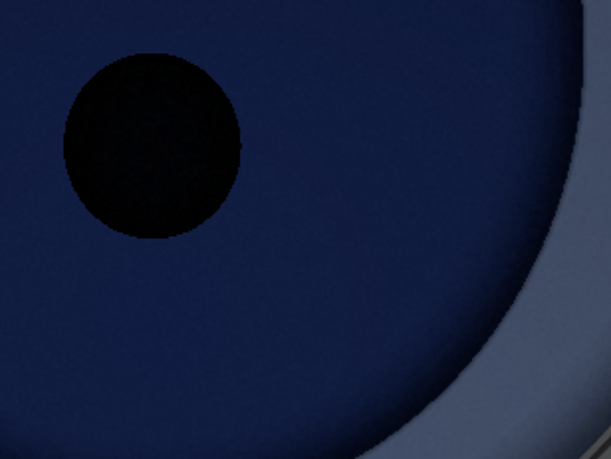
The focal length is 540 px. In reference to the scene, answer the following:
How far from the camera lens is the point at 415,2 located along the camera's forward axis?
0.73 inches

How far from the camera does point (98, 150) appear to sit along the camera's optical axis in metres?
0.019

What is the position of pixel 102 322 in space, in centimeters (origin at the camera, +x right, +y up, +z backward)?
(-0.7, -0.3, -1.7)

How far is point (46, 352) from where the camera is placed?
0.055 ft

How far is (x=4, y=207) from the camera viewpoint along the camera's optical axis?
0.052 ft

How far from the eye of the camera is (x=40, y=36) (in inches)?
0.61

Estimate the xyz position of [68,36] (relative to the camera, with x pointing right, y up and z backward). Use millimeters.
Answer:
(-7, 6, -16)

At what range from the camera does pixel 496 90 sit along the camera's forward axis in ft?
0.065

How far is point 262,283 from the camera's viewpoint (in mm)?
18

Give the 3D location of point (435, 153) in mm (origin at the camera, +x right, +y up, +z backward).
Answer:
(4, 2, -19)

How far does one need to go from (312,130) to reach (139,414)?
0.011 meters

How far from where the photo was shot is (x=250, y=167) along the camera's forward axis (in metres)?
0.018

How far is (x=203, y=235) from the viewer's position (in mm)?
18
